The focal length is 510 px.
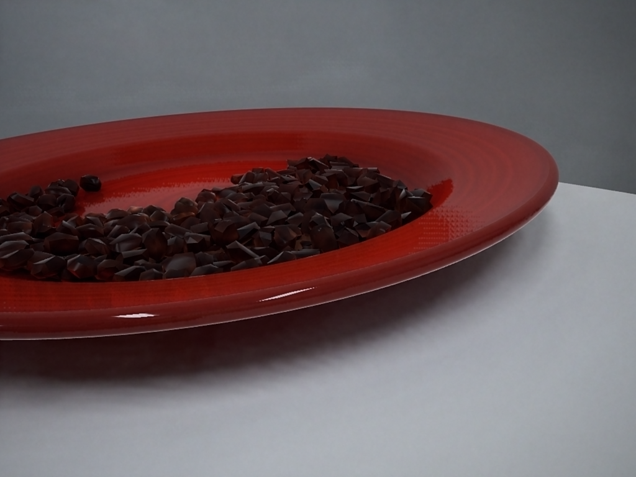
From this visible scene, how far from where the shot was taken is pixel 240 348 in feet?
0.388

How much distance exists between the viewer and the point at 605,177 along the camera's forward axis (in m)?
0.563

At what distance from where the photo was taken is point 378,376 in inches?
4.18

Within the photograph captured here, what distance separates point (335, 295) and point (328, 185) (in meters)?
0.118

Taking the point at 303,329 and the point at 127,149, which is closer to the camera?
the point at 303,329

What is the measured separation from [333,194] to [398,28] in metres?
0.355

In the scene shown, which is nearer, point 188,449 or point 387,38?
point 188,449

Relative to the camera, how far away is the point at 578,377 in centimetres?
10.3

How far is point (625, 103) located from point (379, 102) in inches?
10.33

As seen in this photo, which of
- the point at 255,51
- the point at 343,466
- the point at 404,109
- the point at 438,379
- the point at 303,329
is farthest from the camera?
the point at 404,109

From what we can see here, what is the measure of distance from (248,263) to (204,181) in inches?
4.88

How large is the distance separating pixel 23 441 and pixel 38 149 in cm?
20.3

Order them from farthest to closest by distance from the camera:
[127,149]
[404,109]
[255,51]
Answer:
[404,109] → [255,51] → [127,149]

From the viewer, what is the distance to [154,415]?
3.86 inches

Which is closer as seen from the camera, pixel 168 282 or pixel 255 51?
pixel 168 282

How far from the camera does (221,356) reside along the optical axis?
0.115m

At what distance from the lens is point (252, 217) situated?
6.76 inches

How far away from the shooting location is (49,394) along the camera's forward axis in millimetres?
106

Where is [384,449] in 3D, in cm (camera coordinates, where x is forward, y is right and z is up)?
(8.8, 1.1, -3.6)

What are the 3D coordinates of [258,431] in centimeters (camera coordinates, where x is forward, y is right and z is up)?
(9.3, -1.1, -3.5)

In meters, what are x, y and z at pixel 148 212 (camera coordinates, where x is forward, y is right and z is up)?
(0.182, -0.060, 0.009)

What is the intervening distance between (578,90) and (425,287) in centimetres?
47.7

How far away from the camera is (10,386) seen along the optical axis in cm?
10.9
